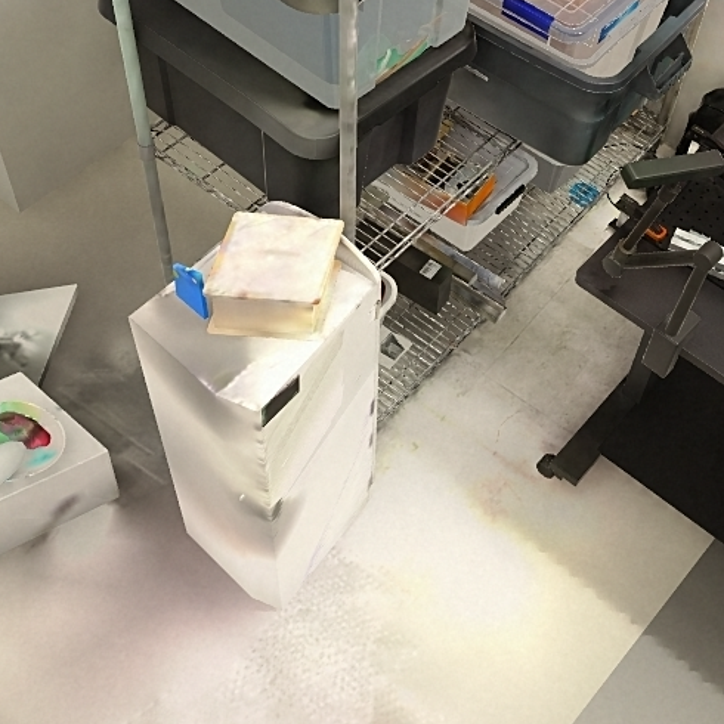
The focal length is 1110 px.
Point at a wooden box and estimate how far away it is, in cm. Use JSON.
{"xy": [290, 266], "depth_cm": 168.8}
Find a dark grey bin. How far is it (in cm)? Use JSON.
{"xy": [550, 90], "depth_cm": 204.8}
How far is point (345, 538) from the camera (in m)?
2.355
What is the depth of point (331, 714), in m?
2.126
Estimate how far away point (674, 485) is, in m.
2.444
